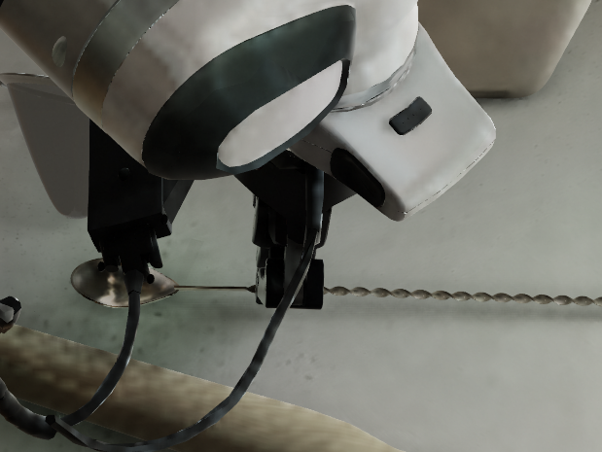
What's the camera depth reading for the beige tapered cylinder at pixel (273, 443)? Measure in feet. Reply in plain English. That's 7.5 feet.
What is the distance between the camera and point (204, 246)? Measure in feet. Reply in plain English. 7.9 feet from the camera.
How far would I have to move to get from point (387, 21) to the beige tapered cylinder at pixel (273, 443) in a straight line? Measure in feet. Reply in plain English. Around 0.8 feet.
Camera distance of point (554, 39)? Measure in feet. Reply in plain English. 7.9 feet, roughly.
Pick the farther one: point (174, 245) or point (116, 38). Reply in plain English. Point (174, 245) is deeper.
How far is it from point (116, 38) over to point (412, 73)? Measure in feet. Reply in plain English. It comes to 0.6 feet.
